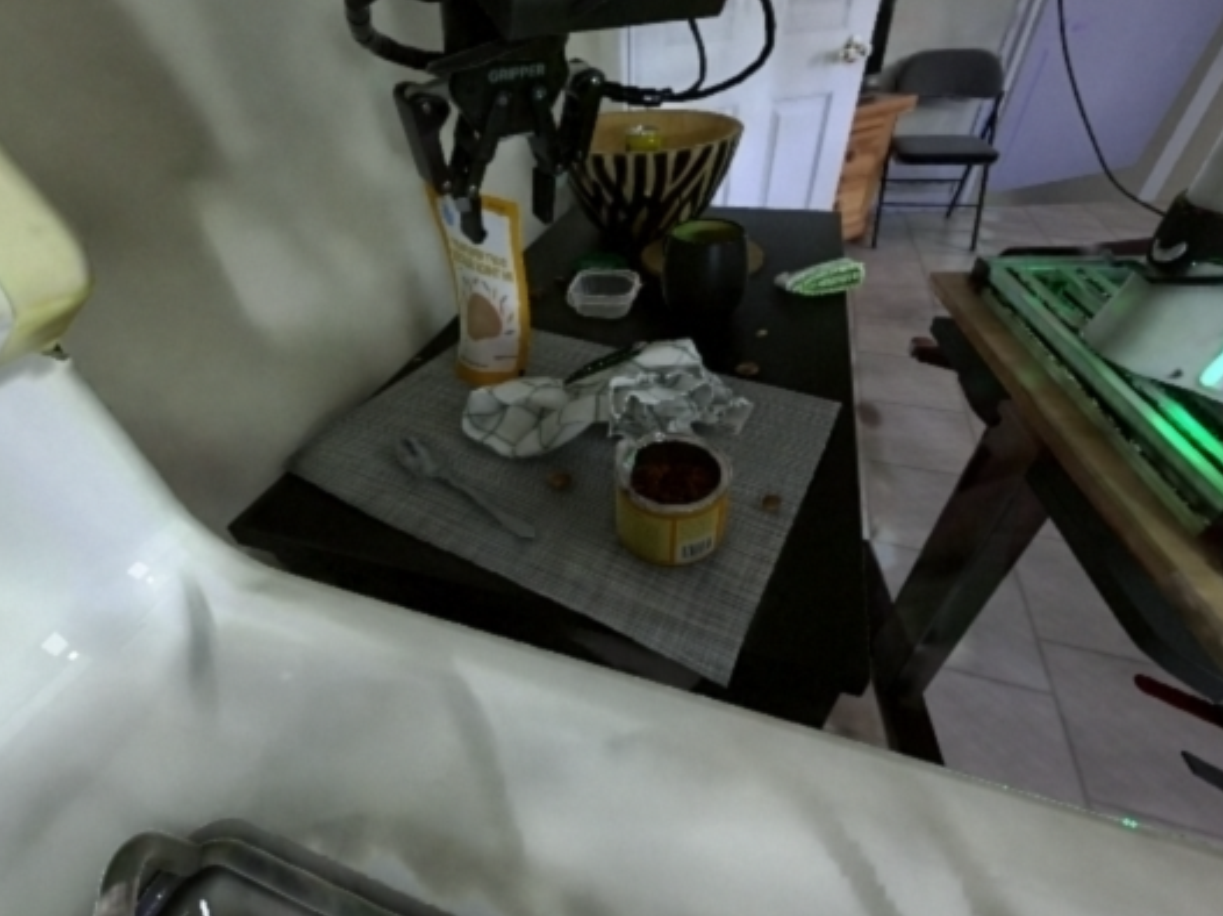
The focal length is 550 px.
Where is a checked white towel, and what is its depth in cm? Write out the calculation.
Pixel: (668, 380)
Opposite edges: (462, 417), (722, 381)
Apparent size = √((722 − 462)² + (417 − 381)²) = 262 px
Real size ≈ 25.8 cm
Distance from the camera = focal length × real size ÷ apparent size = 550 × 25.8 ÷ 262 = 54.2 cm
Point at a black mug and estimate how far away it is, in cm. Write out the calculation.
Pixel: (707, 296)
Opposite edges: (705, 219), (705, 325)
Apparent size = 325 − 219 = 106 px
Real size ≈ 13.4 cm
Distance from the camera = focal length × real size ÷ apparent size = 550 × 13.4 ÷ 106 = 69.5 cm
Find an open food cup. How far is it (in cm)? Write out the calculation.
Pixel: (694, 542)
Opposite edges: (673, 433), (673, 567)
Apparent size = 567 − 433 = 134 px
Real size ≈ 10.3 cm
Distance from the camera = focal length × real size ÷ apparent size = 550 × 10.3 ÷ 134 = 42.3 cm
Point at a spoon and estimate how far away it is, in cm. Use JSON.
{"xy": [412, 454], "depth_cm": 51.6}
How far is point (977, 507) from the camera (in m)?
0.69
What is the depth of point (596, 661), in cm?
47.1
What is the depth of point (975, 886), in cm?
13.0
